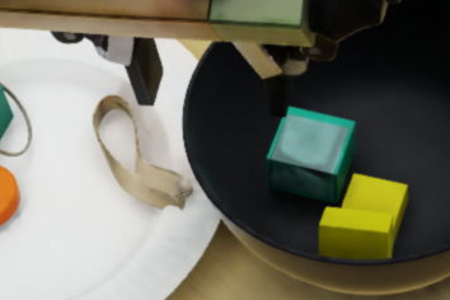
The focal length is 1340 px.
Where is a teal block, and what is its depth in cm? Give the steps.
Location: (317, 165)
Edge pixels: (300, 195), (321, 113)
Apparent span = √((321 − 300)² + (195 − 113)²) = 85 px
Real span ≈ 4.1 cm
Distance from the camera = focal length × real span / apparent span = 1340 × 4.1 / 85 = 64.6 cm
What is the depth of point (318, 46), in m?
0.533
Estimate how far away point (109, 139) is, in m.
0.698
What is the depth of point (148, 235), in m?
0.647
